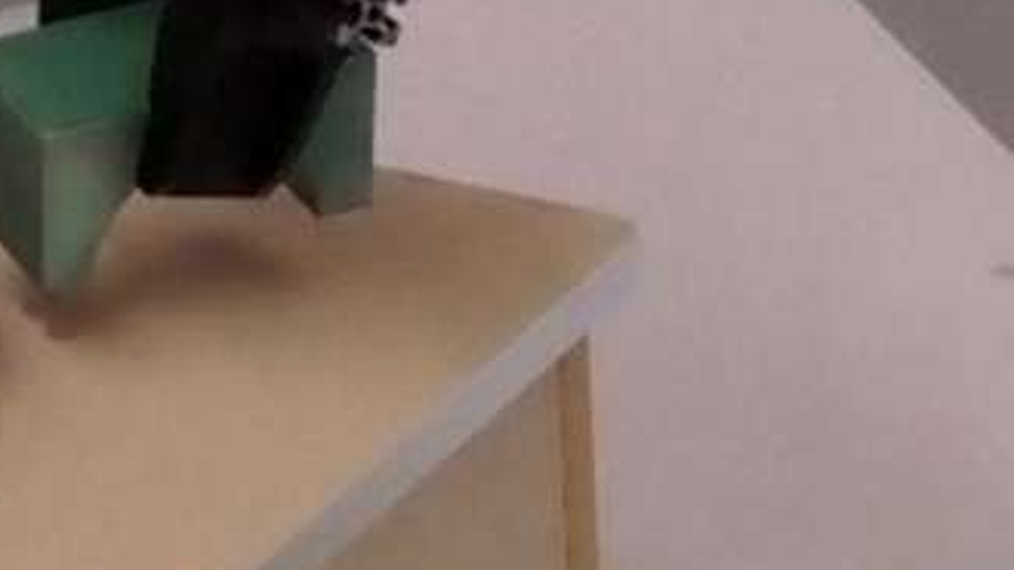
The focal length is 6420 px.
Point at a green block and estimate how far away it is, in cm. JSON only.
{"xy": [32, 127], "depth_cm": 98.7}
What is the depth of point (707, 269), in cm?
125.2
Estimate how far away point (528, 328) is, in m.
1.005
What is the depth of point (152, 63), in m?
1.002
